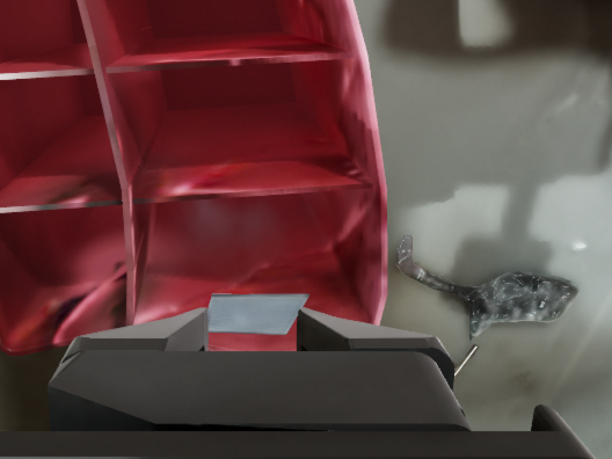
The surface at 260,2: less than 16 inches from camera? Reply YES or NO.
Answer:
YES
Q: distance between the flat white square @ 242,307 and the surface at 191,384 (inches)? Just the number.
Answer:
3.1
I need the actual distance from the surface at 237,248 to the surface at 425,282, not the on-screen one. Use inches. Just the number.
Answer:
5.1
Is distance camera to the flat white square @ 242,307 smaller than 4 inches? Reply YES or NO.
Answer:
NO
